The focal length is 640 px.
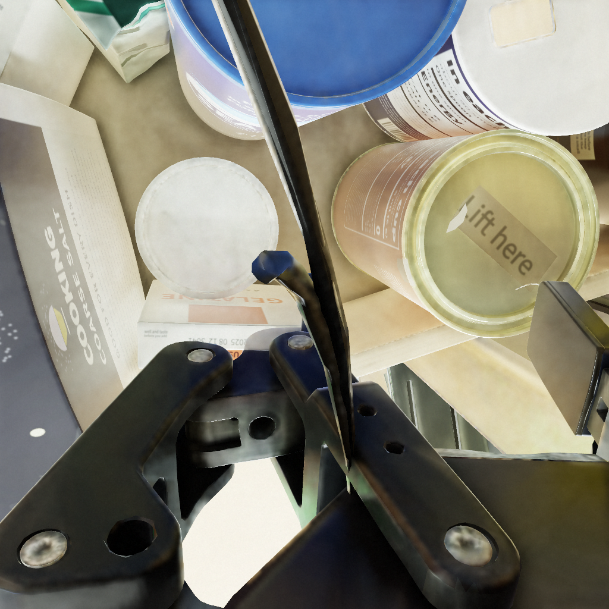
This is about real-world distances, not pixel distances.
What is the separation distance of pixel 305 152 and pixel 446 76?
0.125 m

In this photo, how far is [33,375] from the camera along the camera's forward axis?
0.173m

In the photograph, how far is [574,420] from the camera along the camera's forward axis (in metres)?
0.138

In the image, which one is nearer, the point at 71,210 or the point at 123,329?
the point at 71,210

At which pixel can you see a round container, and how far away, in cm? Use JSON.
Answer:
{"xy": [513, 236], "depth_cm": 24.1}

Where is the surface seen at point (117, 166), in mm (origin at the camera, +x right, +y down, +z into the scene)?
(-97, -71, 331)

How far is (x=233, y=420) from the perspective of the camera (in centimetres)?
12.0

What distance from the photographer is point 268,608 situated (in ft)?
0.233

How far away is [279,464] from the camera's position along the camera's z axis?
12.3cm

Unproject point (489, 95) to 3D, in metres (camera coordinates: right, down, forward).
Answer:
(0.063, -0.071, 0.216)

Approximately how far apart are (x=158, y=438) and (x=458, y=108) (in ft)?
0.628

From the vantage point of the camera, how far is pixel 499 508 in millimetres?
86

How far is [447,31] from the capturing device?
0.150 meters

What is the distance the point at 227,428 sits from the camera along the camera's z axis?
120mm

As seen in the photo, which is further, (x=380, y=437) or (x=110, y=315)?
(x=110, y=315)

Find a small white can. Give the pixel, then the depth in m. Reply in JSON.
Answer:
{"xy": [216, 229], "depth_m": 0.288}

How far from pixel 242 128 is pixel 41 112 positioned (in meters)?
0.076

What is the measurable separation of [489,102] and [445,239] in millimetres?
50

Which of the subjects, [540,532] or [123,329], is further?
[123,329]
